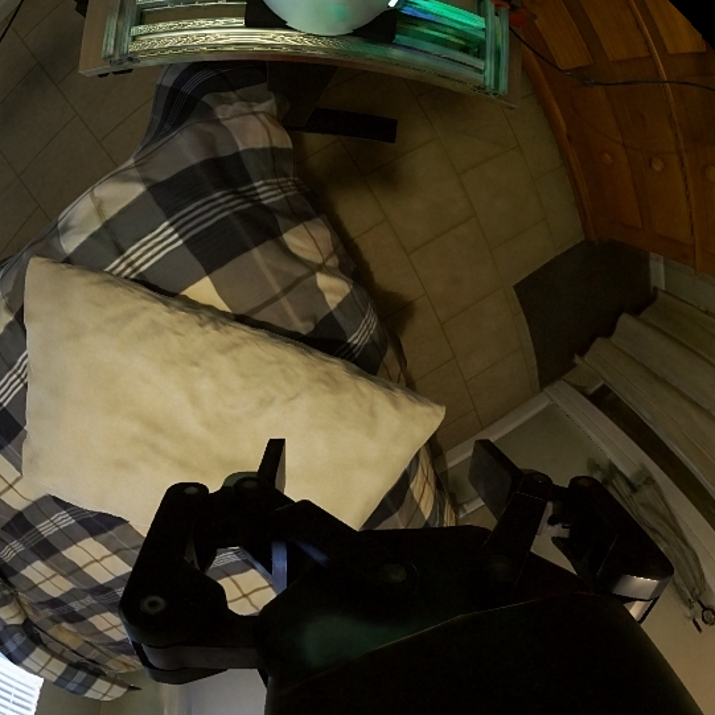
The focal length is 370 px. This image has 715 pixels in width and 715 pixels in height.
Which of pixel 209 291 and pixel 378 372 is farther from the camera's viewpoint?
pixel 378 372

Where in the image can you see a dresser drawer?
(615, 163)

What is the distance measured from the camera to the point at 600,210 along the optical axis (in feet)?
3.836

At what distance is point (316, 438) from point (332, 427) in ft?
0.091

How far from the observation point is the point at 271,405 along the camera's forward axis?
19.18 inches

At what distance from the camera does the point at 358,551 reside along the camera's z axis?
0.243 ft

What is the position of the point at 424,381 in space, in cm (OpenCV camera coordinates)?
(27.6, 9.4, 148.8)

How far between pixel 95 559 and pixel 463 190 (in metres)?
1.607

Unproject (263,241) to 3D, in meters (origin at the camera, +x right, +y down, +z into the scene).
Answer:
(-0.128, -0.166, 0.492)

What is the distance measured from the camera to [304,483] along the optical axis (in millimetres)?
535

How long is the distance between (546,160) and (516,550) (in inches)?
61.63

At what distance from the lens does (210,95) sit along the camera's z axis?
0.474 metres

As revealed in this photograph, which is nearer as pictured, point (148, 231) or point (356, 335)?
point (148, 231)

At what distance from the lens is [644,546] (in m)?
0.075

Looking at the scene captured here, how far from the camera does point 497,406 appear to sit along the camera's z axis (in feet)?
5.407

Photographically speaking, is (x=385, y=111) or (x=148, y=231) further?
(x=385, y=111)

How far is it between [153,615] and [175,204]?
1.638ft

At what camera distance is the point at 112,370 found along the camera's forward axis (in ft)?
1.381
